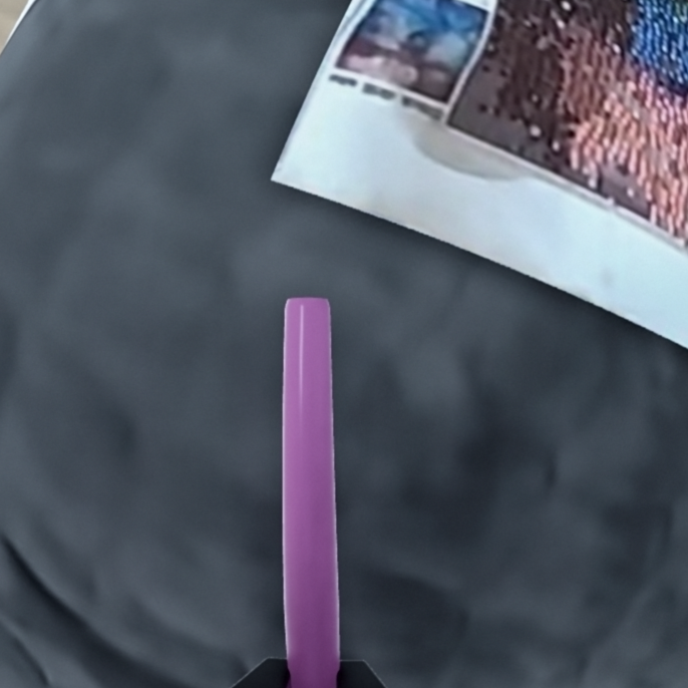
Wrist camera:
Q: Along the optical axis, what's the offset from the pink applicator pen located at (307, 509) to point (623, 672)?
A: Approximately 5.9 cm.
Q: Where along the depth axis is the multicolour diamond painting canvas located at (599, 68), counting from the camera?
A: Approximately 10.7 cm.
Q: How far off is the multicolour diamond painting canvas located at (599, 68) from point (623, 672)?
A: Approximately 17.9 cm.
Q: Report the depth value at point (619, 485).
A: Approximately 11.7 cm.
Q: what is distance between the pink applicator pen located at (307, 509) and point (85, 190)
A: Approximately 10.8 cm.
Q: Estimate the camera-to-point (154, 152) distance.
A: Approximately 11.8 cm.
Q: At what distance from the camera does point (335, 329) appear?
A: Approximately 11.6 cm.
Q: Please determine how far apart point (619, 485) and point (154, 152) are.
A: Approximately 15.3 cm.
